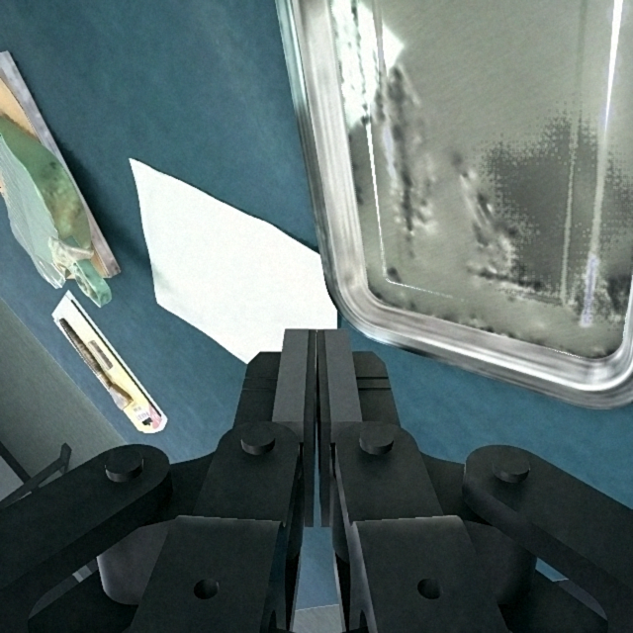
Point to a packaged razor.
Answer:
(66, 318)

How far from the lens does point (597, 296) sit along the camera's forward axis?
0.277 metres

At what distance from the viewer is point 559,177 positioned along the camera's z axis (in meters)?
0.260

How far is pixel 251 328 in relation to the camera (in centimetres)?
48.4

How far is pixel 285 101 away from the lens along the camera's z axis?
0.340m

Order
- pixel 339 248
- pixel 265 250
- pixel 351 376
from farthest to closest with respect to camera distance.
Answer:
pixel 265 250 > pixel 339 248 > pixel 351 376

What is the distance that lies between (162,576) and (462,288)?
11.14 inches

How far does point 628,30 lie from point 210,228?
303 mm

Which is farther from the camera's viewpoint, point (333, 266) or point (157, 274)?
point (157, 274)

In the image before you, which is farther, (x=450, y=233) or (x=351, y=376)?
(x=450, y=233)

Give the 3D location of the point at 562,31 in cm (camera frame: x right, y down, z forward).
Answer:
(9.4, -10.9, 23.0)

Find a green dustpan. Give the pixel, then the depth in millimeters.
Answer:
[48, 224], 517 millimeters

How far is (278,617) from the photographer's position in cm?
7.0

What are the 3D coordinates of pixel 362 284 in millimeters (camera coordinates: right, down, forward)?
(28, -20, 371)

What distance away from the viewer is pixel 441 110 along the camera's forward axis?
279mm

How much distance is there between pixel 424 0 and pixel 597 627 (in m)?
0.249

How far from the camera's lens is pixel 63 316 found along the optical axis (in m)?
0.740

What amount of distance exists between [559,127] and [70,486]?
237mm

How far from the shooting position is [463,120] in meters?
0.274
